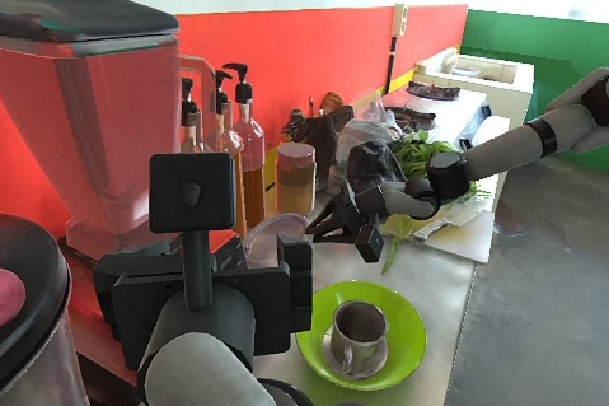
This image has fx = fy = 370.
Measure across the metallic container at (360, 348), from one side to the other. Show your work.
Real span ≈ 9.2 cm
Opposite edges: (323, 341), (386, 341)
Apparent span = 386 - 323 = 63 px
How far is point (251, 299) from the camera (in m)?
0.23
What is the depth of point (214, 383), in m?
0.15
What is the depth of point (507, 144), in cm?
58.8
